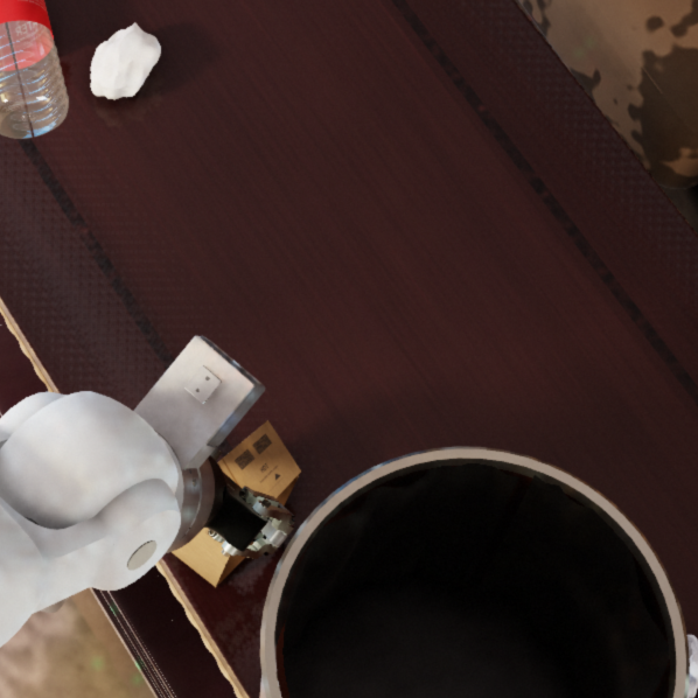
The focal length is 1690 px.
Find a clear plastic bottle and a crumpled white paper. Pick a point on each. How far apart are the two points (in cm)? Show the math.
Clear plastic bottle: at (20, 44), depth ≈ 121.8 cm
Crumpled white paper: at (118, 68), depth ≈ 123.9 cm
Gap in the image plane ≈ 7.0 cm
Depth gap = 123.9 − 121.8 = 2.1 cm
Total distance = √(gap in the image plane² + depth gap²) = √(7.0² + 2.1²) = 7.3 cm
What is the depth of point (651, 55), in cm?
176.1
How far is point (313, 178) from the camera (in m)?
1.253
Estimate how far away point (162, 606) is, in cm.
189.4
